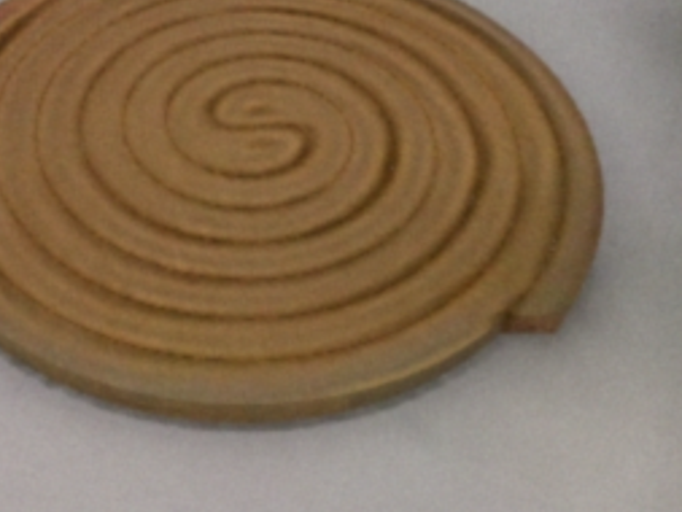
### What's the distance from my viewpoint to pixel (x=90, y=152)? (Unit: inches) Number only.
6.8

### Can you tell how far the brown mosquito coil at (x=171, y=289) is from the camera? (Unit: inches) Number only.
6.0

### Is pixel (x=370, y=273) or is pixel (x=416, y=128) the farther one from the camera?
pixel (x=416, y=128)

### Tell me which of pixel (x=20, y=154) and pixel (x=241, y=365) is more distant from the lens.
pixel (x=20, y=154)

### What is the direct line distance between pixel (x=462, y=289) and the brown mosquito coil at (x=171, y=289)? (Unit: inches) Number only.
1.7

